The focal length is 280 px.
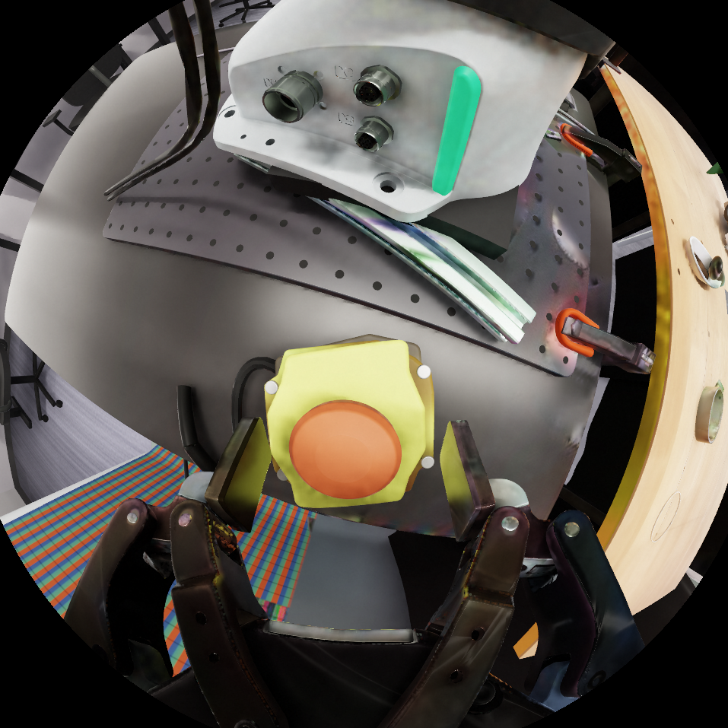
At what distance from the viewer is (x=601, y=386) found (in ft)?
3.375

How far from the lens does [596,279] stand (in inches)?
7.16

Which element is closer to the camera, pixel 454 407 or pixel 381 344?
pixel 381 344

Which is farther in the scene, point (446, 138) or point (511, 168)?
point (511, 168)

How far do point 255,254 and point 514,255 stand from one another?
184 millimetres

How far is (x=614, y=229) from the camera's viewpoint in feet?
2.306

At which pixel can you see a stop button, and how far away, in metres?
[350, 452], 0.093 metres

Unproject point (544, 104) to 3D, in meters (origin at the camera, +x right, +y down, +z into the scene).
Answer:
(0.077, -0.110, 0.061)

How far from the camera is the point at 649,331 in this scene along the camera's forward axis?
746 mm

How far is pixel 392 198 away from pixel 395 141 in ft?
0.100

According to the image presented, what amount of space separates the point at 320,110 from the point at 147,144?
0.282 metres

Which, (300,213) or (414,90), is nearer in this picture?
(414,90)

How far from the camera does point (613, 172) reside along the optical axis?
167mm

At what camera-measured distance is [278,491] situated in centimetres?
18.8

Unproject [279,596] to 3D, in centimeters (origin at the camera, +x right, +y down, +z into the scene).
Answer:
(-19.8, 54.3, 46.6)

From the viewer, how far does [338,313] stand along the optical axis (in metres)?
0.184

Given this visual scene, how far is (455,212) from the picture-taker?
129 millimetres

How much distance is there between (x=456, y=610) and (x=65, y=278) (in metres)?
0.437
